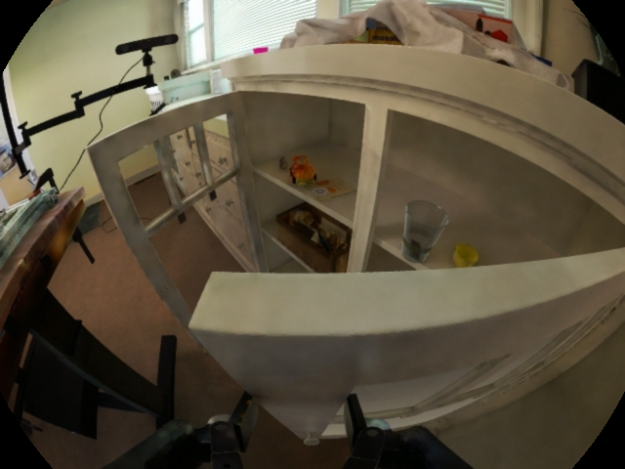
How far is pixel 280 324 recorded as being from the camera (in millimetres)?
65

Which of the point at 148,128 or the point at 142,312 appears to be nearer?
the point at 148,128

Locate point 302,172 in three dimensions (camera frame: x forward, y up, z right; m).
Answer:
(0.672, 0.177, -0.029)

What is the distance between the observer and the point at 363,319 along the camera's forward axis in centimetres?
6.6

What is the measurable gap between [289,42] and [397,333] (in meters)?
0.709

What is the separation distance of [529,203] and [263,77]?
828 millimetres

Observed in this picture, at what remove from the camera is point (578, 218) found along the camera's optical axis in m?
0.383

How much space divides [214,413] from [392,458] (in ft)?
3.386

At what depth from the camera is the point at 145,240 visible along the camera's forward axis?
49.8 cm

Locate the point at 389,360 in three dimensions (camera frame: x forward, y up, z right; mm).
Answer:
(78, -46, 28)

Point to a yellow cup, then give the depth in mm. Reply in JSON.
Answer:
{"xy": [463, 251], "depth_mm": 463}

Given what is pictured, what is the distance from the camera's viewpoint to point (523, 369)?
17.9 centimetres

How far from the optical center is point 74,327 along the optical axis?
0.324m

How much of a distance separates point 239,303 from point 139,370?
1.308 m

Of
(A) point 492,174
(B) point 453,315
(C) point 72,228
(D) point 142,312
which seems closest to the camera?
(B) point 453,315

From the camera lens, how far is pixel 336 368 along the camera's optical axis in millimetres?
81

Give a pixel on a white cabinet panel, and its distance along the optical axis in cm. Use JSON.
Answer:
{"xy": [270, 330], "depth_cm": 6.3}

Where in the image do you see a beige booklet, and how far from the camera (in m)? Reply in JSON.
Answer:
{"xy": [339, 184], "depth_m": 0.713}

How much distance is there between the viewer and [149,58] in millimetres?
404

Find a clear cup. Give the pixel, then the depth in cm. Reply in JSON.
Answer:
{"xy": [413, 249], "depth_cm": 43.9}

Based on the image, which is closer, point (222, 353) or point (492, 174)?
point (222, 353)
